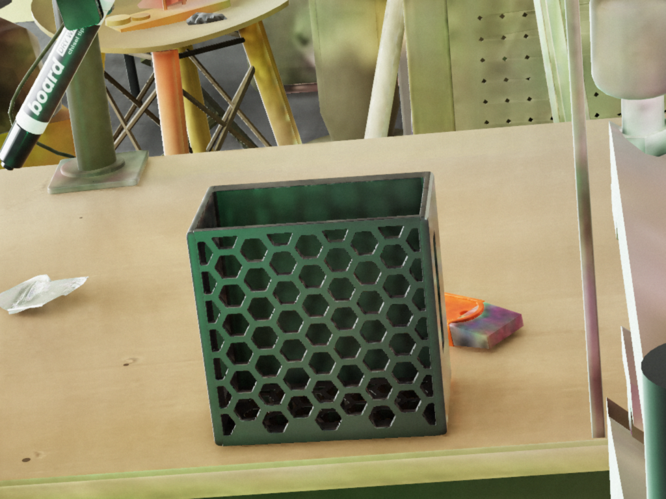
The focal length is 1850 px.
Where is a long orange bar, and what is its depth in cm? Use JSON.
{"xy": [469, 316], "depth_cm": 116.8}
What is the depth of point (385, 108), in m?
2.709
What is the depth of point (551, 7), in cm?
202.0
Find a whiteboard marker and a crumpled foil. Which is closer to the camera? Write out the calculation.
Whiteboard marker: at (32, 117), depth ~ 104.9 cm
Crumpled foil: at (30, 291), depth ~ 131.8 cm
Compare the depths: 104.9 < 131.8
Answer: whiteboard marker
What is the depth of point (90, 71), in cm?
153.6
